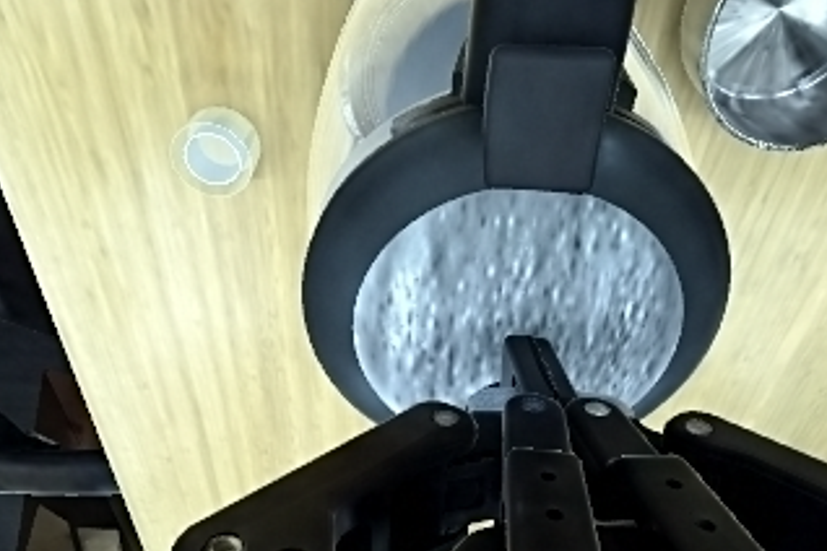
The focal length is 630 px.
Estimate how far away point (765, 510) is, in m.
0.116
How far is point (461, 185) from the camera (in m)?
0.152
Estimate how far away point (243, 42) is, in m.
0.370
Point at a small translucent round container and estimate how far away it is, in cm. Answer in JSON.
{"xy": [227, 154], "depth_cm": 41.2}
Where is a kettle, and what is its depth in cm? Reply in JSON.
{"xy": [464, 227], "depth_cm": 15.5}
